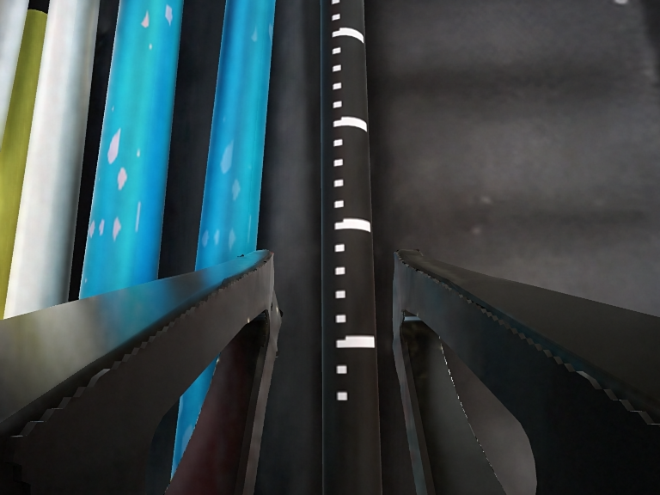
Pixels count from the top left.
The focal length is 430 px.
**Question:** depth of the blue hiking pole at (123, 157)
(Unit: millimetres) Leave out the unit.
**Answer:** 108

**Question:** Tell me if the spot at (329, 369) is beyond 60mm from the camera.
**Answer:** yes

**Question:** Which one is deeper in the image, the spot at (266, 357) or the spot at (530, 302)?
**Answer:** spot at (266, 357)

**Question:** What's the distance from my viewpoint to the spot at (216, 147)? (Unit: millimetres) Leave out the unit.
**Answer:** 111

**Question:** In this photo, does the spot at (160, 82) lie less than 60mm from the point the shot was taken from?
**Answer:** no

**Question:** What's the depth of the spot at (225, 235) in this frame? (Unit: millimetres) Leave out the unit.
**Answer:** 104

